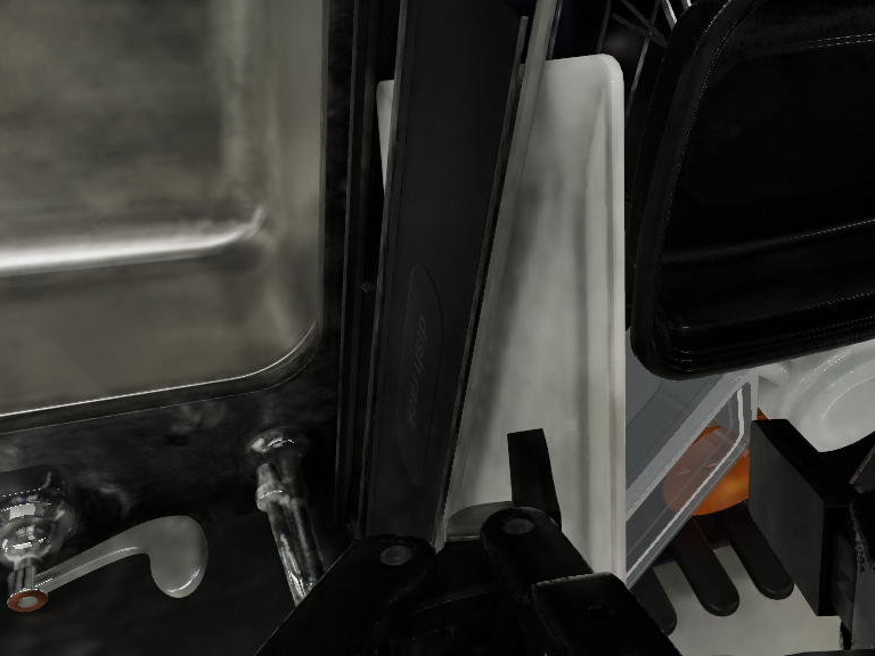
How far must the end effector travel sideways and vertically to aim directly at pixel [239, 551]?
A: 18.4 centimeters to the right, then 20.2 centimeters up
B: 18.4 centimeters to the right, then 20.2 centimeters down
C: 18.4 centimeters to the left, then 20.2 centimeters down
D: 18.4 centimeters to the left, then 20.2 centimeters up
Answer: C
What left-right and up-down translation of the end effector aligns it with the faucet handle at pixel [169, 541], leaving depth alone?
A: 18.7 centimeters to the left, then 13.8 centimeters up
B: 18.7 centimeters to the right, then 13.8 centimeters up
C: 18.7 centimeters to the left, then 13.8 centimeters down
D: 18.7 centimeters to the right, then 13.8 centimeters down
Answer: C
how far r the fingers from pixel [792, 646]
A: 44.4 centimeters
B: 85.0 centimeters
Answer: A
How far apart are the fingertips and pixel [88, 70]?
A: 43.0 centimeters
B: 9.0 centimeters
C: 19.6 centimeters
D: 94.1 centimeters
Answer: A
how far till the fingertips are even with pixel [239, 551]
A: 15.9 centimeters
B: 30.5 centimeters
Answer: B
Is the gripper going to be short of the faucet handle even after moving 8.5 centimeters in the direction it points?
A: No
B: Yes
Answer: B
